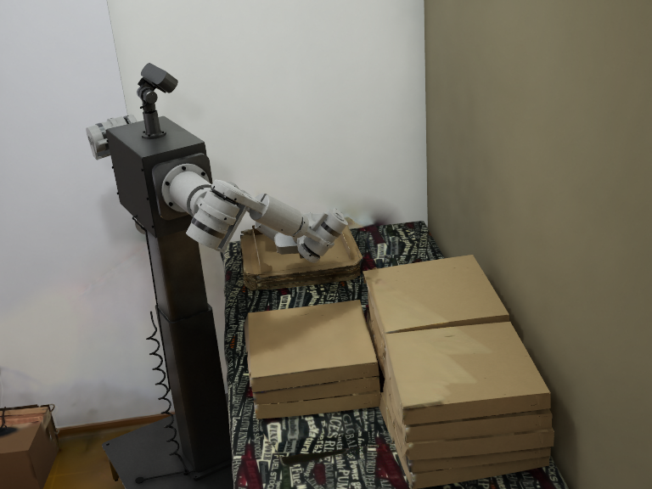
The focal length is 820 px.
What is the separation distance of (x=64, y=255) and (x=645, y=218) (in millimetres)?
2268

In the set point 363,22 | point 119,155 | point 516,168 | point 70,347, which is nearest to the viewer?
point 516,168

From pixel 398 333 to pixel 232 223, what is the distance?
49.1cm

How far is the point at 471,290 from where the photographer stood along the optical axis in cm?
217.6

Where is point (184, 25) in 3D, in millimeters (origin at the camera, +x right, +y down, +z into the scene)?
(-472, -730, 2752)

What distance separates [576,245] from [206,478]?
1.537 metres

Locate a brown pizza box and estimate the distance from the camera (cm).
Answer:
(307,341), 216.6 cm

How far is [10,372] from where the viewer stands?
325.1cm

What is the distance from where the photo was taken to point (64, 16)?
2688 mm

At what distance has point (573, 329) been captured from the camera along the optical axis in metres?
1.744

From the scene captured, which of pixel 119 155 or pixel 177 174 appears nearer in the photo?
pixel 177 174

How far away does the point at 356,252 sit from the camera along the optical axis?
2.818 meters

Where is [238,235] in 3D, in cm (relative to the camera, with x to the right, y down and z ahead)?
(-33.2, -3.4, 311.2)

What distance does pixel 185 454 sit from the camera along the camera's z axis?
2.744 m

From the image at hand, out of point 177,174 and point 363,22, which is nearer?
point 177,174

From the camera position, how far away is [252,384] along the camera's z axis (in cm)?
204.8

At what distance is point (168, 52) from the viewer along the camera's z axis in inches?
109.62

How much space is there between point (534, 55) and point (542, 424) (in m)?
0.802
